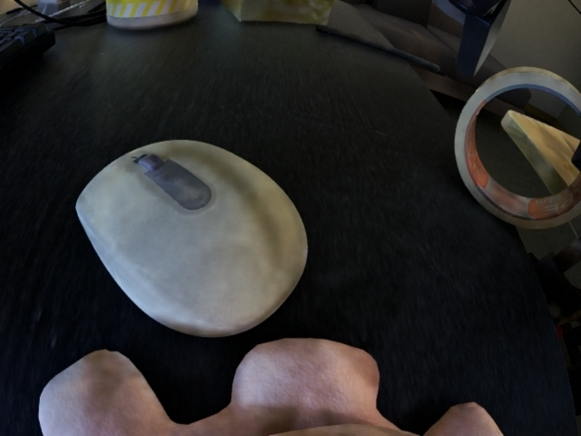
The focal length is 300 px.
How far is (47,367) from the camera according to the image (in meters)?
0.072

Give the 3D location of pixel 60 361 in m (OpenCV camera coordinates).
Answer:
(-0.080, 0.050, 0.075)

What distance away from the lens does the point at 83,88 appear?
0.168m

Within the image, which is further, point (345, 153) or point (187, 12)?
point (187, 12)

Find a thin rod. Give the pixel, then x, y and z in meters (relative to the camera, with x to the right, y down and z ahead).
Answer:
[385, 47], at (0.108, -0.193, 0.292)

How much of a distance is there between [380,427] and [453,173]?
0.171 meters

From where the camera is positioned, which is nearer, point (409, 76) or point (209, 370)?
point (209, 370)

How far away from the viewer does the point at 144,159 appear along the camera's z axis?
0.095 m

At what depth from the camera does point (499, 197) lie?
0.158m

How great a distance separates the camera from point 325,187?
145 millimetres

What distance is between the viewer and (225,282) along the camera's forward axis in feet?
0.254

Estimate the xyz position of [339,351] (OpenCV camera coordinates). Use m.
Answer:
(0.013, 0.036, 0.075)

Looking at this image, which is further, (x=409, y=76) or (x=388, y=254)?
(x=409, y=76)

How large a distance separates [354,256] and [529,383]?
111 mm

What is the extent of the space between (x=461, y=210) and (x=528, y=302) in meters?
0.067

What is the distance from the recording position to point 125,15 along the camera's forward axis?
0.223m

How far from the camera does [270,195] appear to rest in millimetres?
96

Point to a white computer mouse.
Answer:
[219, 226]

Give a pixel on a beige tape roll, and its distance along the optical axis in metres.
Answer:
[492, 191], 0.160 metres

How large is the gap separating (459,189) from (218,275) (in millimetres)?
158
